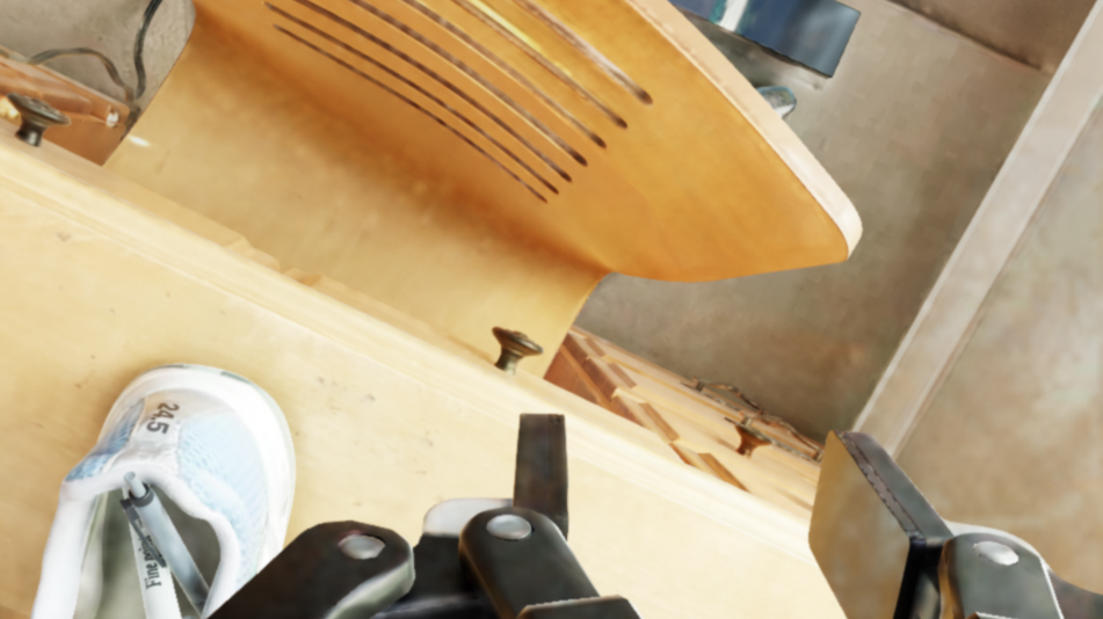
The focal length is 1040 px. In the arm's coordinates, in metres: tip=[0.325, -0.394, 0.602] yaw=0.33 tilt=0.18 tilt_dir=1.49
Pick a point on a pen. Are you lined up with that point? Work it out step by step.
Pen: pixel (151, 509)
Going straight down, the gripper lands at: (476, 232)
Gap right in the image ≈ -0.135 m
Gap up in the image ≈ -0.075 m
Image right, in the arm's axes = (cos(yaw), sin(yaw)) = (cos(0.33), sin(0.33)) = (0.946, 0.324)
Image up, in the arm's axes = (-sin(yaw), cos(yaw)) = (-0.324, 0.946)
Move = gap right × image right + gap up × image up = -0.135 × (0.946, 0.324) + (-0.075) × (-0.324, 0.946) = (-0.103, -0.115) m
Target = tip + move = (0.325, -0.394) + (-0.103, -0.115) = (0.222, -0.509) m
Length of the move = √((-0.103)² + (-0.115)²) = 0.154 m
Lined up (within 0.02 m)? 0.154 ≥ 0.02, so no
